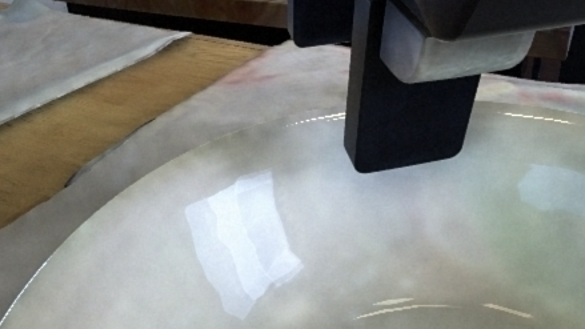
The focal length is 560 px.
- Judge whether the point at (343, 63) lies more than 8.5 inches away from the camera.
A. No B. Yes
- B
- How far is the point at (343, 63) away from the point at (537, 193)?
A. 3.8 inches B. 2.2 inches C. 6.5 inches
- C
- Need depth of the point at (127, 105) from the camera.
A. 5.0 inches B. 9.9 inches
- B
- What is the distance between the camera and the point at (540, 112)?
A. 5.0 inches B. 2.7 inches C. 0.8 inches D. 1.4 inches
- A
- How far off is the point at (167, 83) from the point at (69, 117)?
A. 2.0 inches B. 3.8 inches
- A
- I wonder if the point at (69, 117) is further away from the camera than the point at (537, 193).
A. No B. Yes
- B
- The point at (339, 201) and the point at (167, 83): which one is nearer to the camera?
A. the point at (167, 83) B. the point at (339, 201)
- B
